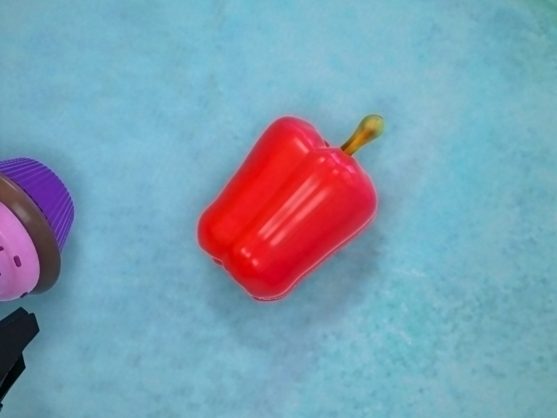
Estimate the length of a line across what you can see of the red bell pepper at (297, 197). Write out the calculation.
True size ≈ 7.3 cm
Opposite edges: (227, 273), (375, 114)
Size in pixels = √((375 - 227)² + (273 - 114)²) = 217 px
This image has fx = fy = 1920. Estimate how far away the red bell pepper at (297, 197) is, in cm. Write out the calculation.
Distance from the camera = focal length · true size / size in pixels = 1920 · 7.3 / 217 = 64.6 cm
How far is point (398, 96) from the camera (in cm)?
69.4
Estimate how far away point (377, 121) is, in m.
0.650
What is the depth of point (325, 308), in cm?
67.4
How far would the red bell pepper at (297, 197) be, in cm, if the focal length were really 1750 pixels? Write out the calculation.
Distance from the camera = focal length · true size / size in pixels = 1750 · 7.3 / 217 = 58.9 cm
